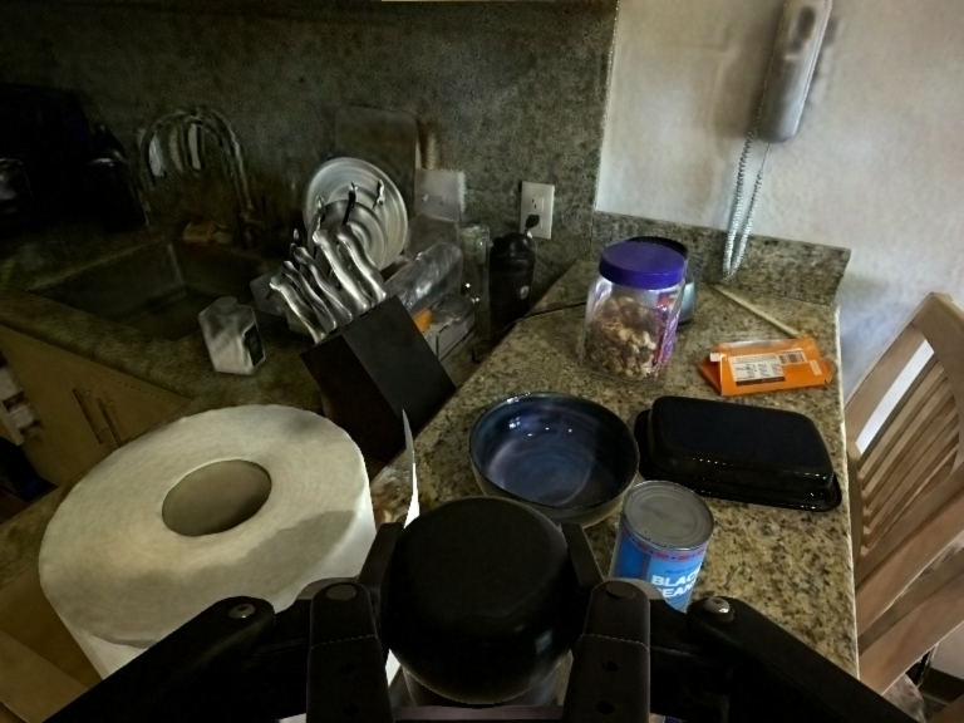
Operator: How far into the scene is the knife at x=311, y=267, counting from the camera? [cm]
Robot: Approx. 77 centimetres
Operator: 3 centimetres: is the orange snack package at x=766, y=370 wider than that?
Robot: Yes
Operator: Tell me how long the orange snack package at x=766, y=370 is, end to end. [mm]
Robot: Approx. 194 millimetres
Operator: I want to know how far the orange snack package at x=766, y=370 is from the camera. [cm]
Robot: Approx. 80 centimetres
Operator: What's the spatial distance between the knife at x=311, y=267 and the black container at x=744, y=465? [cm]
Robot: Approx. 60 centimetres
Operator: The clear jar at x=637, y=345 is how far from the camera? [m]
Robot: Approx. 0.77 metres
